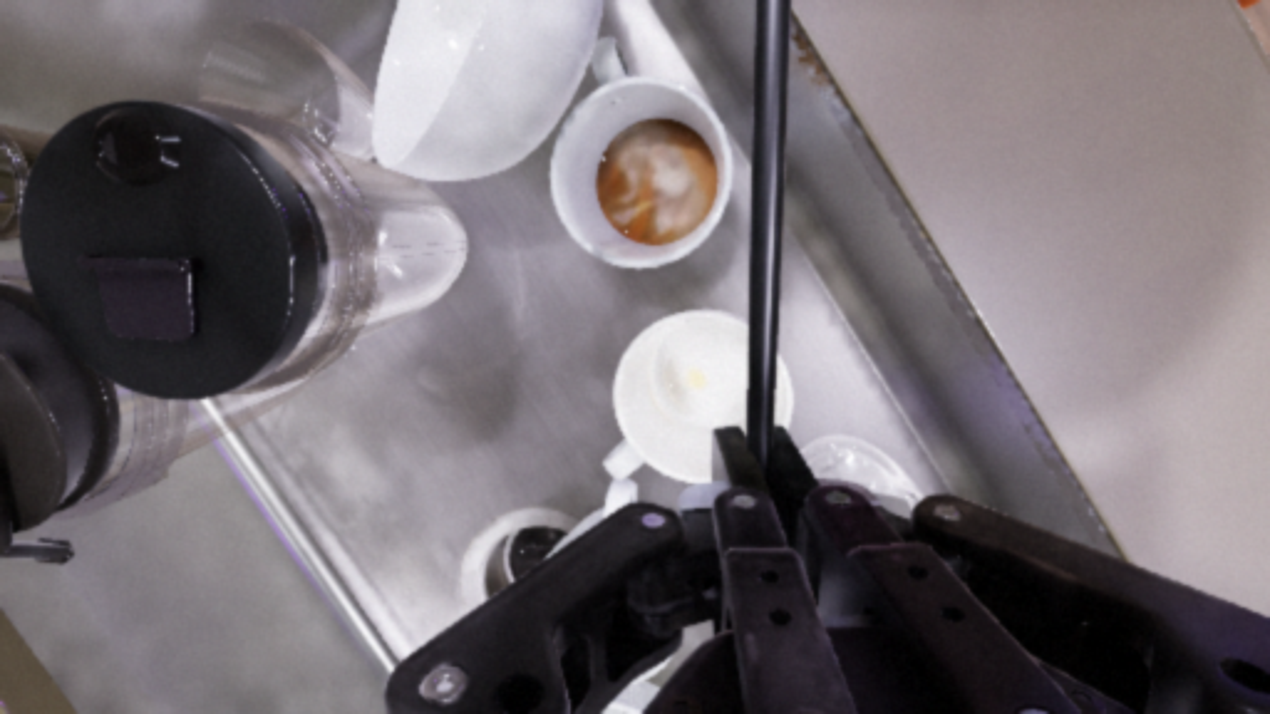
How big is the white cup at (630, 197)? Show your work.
True size ≈ 9.0 cm
Opposite edges: (605, 261), (678, 82)
Size in pixels = sqrt((678 - 605)^2 + (261 - 82)^2) = 193 px
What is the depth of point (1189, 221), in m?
0.175
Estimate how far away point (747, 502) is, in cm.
12.2
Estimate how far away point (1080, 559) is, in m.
0.103
